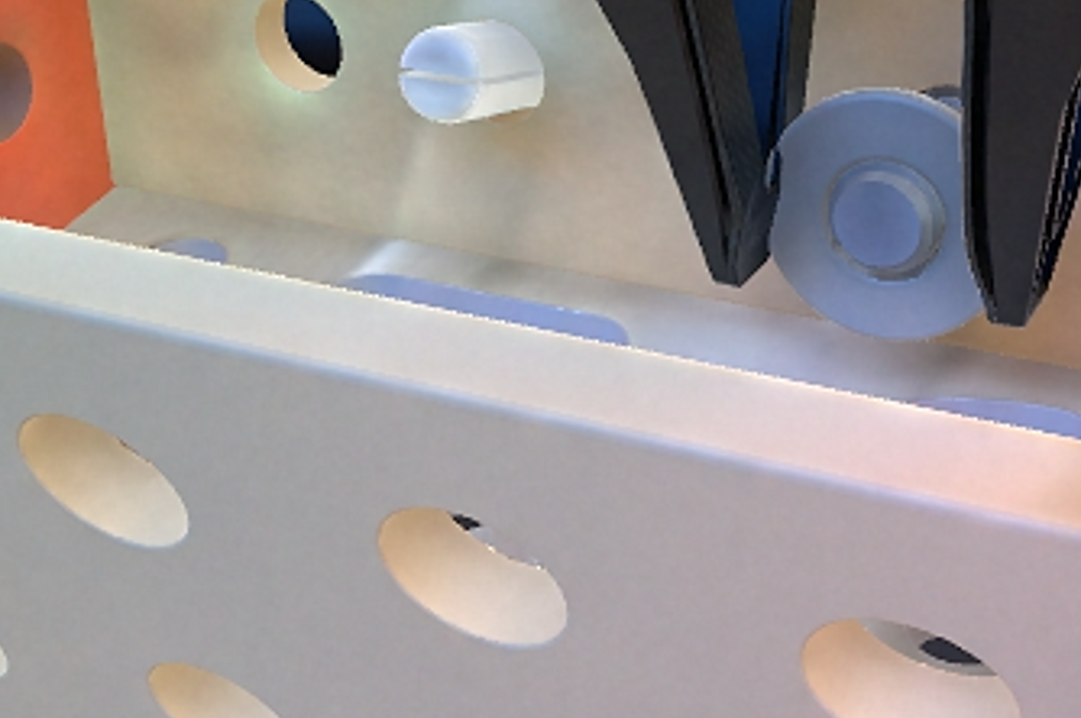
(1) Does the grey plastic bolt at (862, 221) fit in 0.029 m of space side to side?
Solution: Yes.
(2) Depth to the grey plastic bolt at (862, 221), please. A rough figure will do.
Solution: Approx. 0.23 m.
